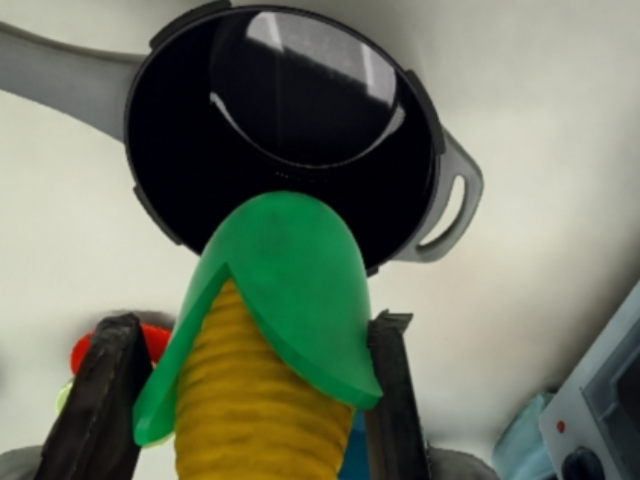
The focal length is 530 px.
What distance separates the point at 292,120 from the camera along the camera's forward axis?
0.851 feet

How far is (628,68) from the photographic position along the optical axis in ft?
0.84

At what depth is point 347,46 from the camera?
0.765 ft

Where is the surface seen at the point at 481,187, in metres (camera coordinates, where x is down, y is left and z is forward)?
(-0.019, -0.058, 0.190)

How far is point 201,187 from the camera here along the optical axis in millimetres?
240

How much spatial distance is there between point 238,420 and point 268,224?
4.2 centimetres

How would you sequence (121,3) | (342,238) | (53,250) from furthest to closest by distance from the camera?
(53,250) > (121,3) > (342,238)

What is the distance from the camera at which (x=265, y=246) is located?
0.11 meters

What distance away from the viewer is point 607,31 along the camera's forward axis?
0.808 ft

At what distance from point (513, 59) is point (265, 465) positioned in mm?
230

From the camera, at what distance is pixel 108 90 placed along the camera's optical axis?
186 millimetres

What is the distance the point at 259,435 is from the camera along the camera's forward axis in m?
0.09

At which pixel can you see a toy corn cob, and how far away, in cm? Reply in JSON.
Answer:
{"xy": [223, 385], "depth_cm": 9.6}

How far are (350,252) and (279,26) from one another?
0.15 meters

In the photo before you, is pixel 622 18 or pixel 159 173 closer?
pixel 159 173

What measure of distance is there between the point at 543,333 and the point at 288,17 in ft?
0.89

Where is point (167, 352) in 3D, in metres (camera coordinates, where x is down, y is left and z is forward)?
(0.022, 0.030, 0.104)
